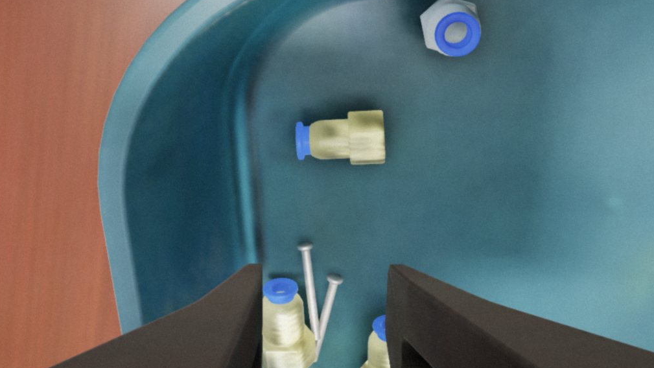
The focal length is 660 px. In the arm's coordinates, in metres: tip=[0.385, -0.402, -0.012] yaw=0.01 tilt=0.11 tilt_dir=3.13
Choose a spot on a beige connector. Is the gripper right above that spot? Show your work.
Beige connector: pixel (343, 133)
Where the gripper would land: (334, 151)
Gap right in the picture: about 0.003 m
Gap up in the picture: about 0.009 m
Picture right, in the arm's axes = (cos(yaw), sin(yaw)) = (cos(0.01), sin(0.01)) = (1.000, 0.010)
Picture up, in the arm's axes = (-sin(yaw), cos(yaw)) = (-0.010, 1.000)
Move = gap right * picture right + gap up * picture up = 0.003 * (1.000, 0.010) + 0.009 * (-0.010, 1.000) = (0.003, 0.009) m
Goal = tip + move = (0.385, -0.402) + (0.003, 0.009) = (0.388, -0.393) m
Length of the move = sqrt(0.003^2 + 0.009^2) = 0.009 m
Lined up (within 0.02 m)? 0.009 < 0.02, so yes
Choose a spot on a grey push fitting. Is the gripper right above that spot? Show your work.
Grey push fitting: pixel (456, 17)
Where the gripper would land: (334, 151)
Gap right in the picture: about 0.028 m
Gap up in the picture: about 0.043 m
Picture right, in the arm's axes = (cos(yaw), sin(yaw)) = (cos(0.01), sin(0.01)) = (1.000, 0.010)
Picture up, in the arm's axes = (-sin(yaw), cos(yaw)) = (-0.010, 1.000)
Move = gap right * picture right + gap up * picture up = 0.028 * (1.000, 0.010) + 0.043 * (-0.010, 1.000) = (0.028, 0.043) m
Goal = tip + move = (0.385, -0.402) + (0.028, 0.043) = (0.413, -0.359) m
Length of the move = sqrt(0.028^2 + 0.043^2) = 0.051 m
Lined up (within 0.02 m)? 0.051 >= 0.02, so no
